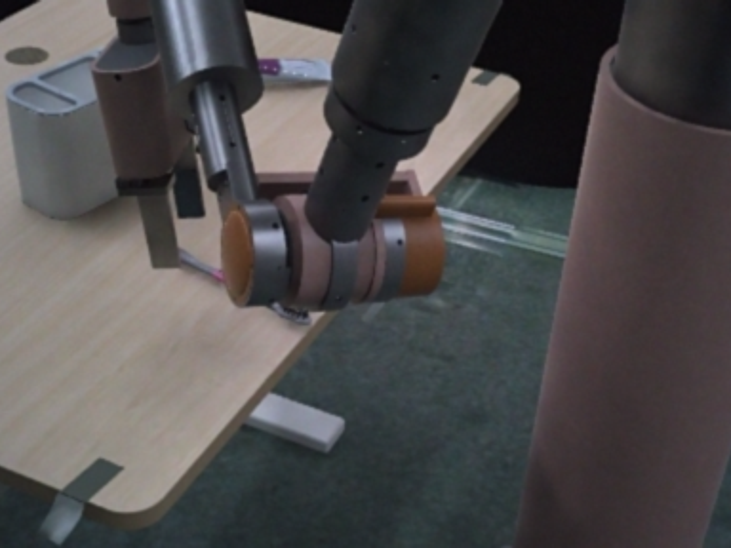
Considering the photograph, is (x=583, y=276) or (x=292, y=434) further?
(x=292, y=434)

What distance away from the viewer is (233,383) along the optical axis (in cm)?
98.0

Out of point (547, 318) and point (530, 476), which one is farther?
point (547, 318)

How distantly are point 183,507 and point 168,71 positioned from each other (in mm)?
1016

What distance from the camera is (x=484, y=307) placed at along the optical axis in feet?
6.889

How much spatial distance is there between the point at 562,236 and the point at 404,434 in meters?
0.618

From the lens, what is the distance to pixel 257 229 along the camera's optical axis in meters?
0.704

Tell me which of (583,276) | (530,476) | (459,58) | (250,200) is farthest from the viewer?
(530,476)

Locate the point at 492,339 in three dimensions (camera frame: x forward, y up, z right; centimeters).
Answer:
(202.7, -10.6, 20.5)

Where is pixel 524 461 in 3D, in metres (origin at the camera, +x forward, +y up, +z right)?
(1.793, -0.269, 0.228)

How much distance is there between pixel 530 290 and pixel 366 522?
62.9cm

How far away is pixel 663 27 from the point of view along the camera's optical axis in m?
0.873

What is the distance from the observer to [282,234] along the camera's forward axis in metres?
0.708

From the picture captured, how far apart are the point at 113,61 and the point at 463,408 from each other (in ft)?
3.630

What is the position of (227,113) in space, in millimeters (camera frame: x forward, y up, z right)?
(757, 97, -83)

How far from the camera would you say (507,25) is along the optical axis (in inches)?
96.13

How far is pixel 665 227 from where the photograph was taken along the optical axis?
928 millimetres

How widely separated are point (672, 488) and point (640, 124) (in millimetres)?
341

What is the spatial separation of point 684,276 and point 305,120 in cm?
53.3

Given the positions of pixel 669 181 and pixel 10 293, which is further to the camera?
pixel 10 293

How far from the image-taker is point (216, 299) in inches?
42.13

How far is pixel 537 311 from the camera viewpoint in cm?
210.0

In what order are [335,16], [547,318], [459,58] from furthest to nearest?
[335,16] → [547,318] → [459,58]
